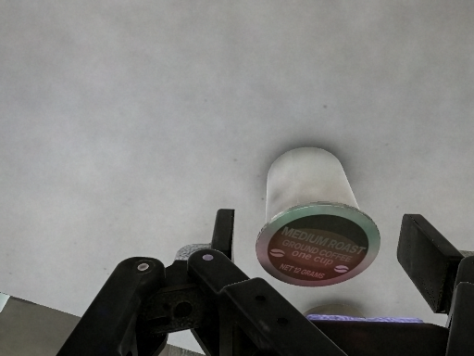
> How far does the hand need to go straight ahead to be even with pixel (306, 313)? Round it. Spell it out.
six centimetres
> wrist view, fingers at pixel (297, 165), up or down?
up
> With 2 centimetres more along my pointing direction, would I still be short of pixel (297, 165)?
no
> Does the ray from the fingers go within 3.7 centimetres of pixel (323, 163)?
yes
